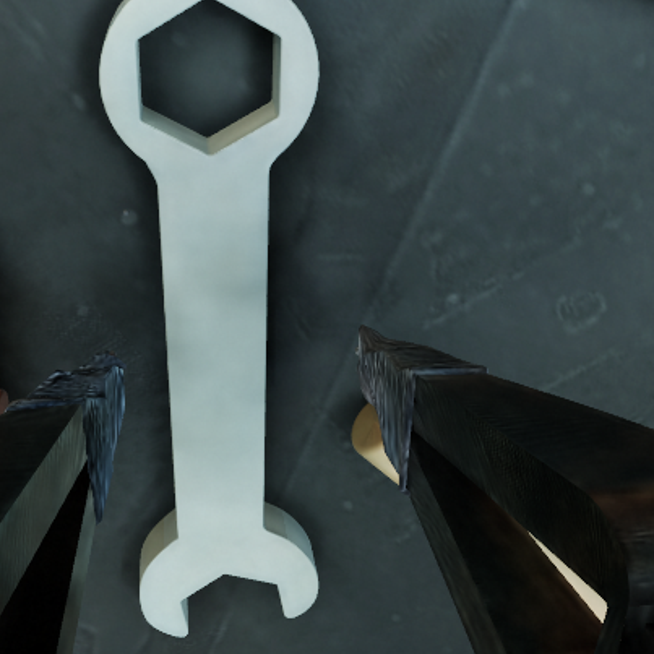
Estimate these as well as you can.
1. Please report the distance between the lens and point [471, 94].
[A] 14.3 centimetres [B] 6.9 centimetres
A
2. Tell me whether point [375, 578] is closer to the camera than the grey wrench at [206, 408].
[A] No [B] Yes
A
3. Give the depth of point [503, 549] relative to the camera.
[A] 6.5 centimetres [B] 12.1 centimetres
B
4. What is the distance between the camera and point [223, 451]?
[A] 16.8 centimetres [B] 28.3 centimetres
A
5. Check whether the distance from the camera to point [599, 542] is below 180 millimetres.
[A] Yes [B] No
A
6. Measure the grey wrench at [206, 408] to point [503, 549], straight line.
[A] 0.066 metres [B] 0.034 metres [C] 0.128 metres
A
